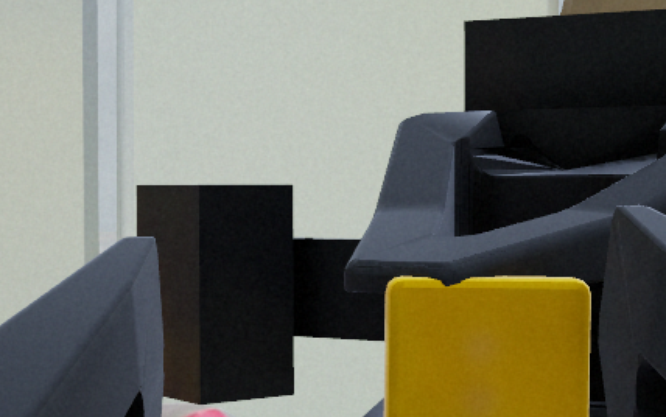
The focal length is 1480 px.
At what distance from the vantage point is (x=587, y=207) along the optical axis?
0.19 meters

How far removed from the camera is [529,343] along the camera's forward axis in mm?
165

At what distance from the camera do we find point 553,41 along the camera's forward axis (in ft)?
0.85

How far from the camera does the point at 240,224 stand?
28.7 cm

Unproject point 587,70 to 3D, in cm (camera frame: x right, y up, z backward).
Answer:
(4.4, 2.4, -25.6)

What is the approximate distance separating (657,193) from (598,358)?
7.2 centimetres

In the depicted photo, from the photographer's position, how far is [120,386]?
106 mm

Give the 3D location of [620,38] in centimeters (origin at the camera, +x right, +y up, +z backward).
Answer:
(4.9, 2.9, -25.3)

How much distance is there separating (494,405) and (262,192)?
0.13 m

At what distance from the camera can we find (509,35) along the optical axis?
262 mm

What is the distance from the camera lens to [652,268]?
0.11 m

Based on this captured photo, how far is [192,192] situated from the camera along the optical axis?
283 mm

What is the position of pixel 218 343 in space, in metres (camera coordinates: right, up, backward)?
(-0.022, -0.026, -0.285)

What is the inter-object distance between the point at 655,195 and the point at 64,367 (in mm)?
116

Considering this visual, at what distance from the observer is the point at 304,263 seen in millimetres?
301
